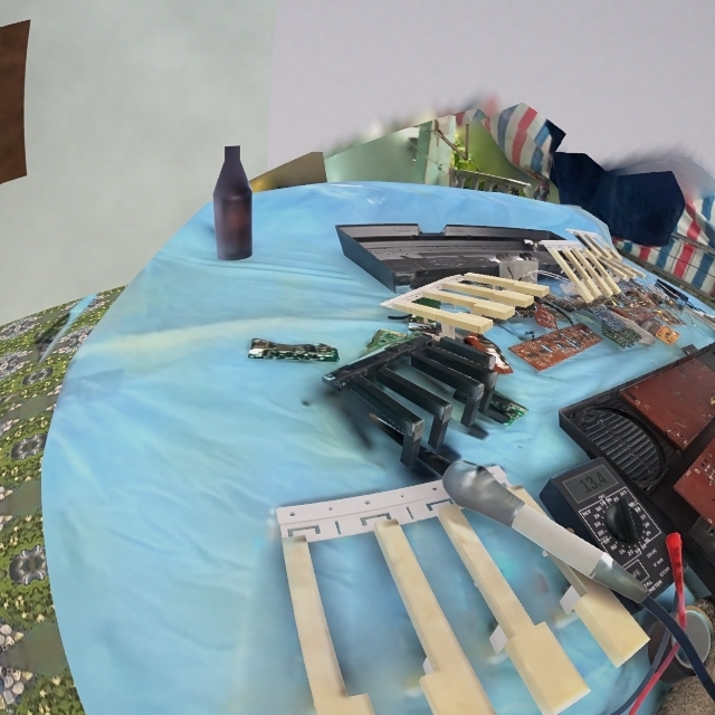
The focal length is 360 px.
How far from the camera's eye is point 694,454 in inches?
9.54

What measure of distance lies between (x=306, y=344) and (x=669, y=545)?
0.36 meters

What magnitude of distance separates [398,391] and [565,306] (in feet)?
1.35

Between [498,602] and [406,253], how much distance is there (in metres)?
0.64

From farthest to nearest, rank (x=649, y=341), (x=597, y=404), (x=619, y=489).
(x=649, y=341) → (x=597, y=404) → (x=619, y=489)

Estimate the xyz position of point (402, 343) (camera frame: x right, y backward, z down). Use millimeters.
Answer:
(42, -332, -13)

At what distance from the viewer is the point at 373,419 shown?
0.916 ft

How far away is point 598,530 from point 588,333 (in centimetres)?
35.9

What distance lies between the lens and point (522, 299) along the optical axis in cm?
37.5

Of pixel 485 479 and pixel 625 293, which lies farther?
pixel 625 293

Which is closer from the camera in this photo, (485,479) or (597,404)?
(485,479)

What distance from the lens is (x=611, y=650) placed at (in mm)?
96

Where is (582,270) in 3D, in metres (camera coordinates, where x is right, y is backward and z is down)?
(0.405, -0.542, -0.156)

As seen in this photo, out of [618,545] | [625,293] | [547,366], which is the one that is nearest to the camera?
[618,545]

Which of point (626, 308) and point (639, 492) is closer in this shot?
point (639, 492)

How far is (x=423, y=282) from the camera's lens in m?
0.51

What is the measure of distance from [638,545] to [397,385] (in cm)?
20.9

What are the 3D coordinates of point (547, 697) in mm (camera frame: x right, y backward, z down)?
(77, -82, 138)

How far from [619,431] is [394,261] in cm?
46.8

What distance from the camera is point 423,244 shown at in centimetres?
71.7

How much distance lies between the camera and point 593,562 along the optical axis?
133mm

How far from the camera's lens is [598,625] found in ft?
0.36

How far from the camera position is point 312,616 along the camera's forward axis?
0.13m
